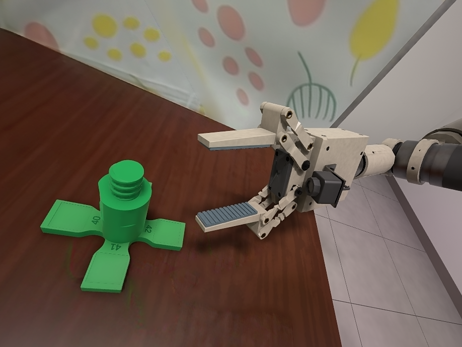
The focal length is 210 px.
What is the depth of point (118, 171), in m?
0.163
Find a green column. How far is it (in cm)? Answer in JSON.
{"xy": [117, 226], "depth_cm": 19.4}
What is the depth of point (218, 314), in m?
0.236
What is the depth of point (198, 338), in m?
0.215
